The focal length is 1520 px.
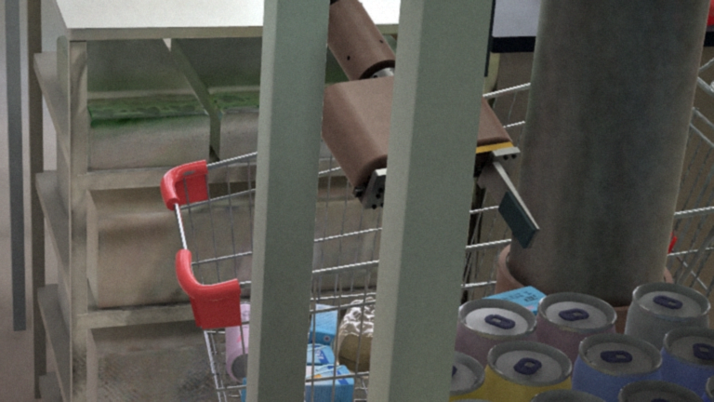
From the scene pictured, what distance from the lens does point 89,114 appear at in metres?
2.067

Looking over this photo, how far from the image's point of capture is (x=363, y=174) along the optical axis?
3.819 feet

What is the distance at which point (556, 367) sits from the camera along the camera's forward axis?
0.929m

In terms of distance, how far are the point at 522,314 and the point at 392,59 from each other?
330 millimetres

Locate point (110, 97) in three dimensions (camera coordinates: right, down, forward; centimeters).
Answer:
(-34.6, -14.5, 212.6)

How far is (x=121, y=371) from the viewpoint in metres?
2.214

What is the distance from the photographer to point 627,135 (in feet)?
4.596

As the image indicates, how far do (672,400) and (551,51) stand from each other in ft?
1.871

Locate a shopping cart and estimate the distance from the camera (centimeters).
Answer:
(190, 185), 204.9 centimeters

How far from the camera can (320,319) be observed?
6.903 feet

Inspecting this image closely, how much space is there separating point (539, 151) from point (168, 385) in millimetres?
973

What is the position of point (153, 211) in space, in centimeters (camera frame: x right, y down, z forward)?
(-28.5, 1.5, 213.1)

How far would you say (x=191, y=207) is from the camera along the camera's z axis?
2.057m

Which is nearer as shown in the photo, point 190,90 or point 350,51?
point 350,51

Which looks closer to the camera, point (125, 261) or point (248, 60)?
point (125, 261)

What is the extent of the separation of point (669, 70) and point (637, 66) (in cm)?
3.4

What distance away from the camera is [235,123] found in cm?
211.3

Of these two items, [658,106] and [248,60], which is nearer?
[658,106]
